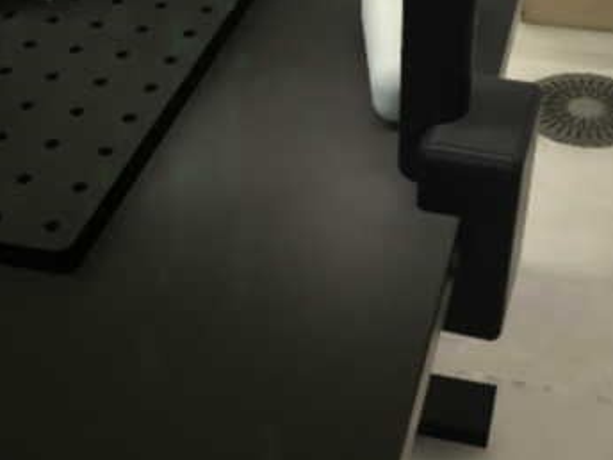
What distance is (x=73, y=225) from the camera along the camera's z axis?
1.250 ft

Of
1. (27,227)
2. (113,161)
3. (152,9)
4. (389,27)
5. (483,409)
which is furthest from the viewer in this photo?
(483,409)

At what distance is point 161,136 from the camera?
44.2cm

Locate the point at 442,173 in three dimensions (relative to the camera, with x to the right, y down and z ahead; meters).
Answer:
(0.053, -0.022, 0.384)

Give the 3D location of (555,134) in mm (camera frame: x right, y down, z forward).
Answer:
(420, -161, 1692)

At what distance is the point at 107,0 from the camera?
20.58 inches

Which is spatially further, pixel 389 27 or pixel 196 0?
pixel 196 0

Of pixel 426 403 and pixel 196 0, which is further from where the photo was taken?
pixel 426 403

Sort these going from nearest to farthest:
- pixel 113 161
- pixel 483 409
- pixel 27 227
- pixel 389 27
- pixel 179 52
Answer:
pixel 27 227
pixel 113 161
pixel 389 27
pixel 179 52
pixel 483 409

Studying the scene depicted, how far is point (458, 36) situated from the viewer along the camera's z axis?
367 millimetres

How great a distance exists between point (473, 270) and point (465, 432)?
795 millimetres

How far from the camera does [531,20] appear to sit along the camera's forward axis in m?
1.98

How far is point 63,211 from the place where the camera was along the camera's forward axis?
1.273 ft

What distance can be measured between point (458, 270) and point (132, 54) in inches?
7.52

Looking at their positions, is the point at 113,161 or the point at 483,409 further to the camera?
the point at 483,409

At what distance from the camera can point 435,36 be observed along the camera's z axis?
14.41 inches

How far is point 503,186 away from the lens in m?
0.38

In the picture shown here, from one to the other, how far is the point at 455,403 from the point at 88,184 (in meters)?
0.86

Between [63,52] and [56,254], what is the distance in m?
0.15

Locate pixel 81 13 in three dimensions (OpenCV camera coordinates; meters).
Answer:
(-0.118, -0.113, 0.513)

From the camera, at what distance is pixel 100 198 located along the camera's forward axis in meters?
0.39

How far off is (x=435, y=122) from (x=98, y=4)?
0.722 ft

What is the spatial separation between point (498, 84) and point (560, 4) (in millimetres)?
1630
